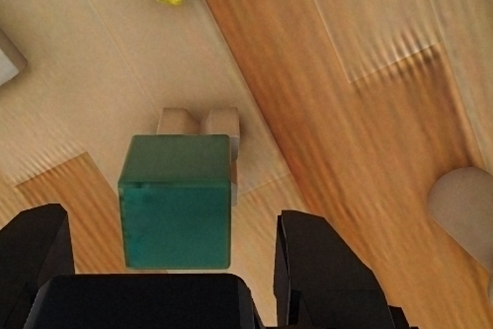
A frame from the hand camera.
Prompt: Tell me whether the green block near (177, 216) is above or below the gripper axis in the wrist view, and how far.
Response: Up: 0.5 centimeters.

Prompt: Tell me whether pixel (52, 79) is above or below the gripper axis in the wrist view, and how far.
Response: Up: 2.4 centimeters.

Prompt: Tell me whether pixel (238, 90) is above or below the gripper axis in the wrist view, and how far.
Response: Up: 2.0 centimeters.

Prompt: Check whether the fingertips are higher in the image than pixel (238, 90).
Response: No.

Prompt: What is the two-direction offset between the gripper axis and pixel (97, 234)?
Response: Left: 3.3 centimeters; down: 3.6 centimeters.

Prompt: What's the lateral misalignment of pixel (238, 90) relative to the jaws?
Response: Right: 1.8 centimeters.

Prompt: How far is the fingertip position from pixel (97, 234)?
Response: ~8.0 centimeters.

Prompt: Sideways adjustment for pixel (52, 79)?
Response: Left: 4.3 centimeters.

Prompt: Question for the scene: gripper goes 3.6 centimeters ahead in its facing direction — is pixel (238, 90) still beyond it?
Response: Yes.

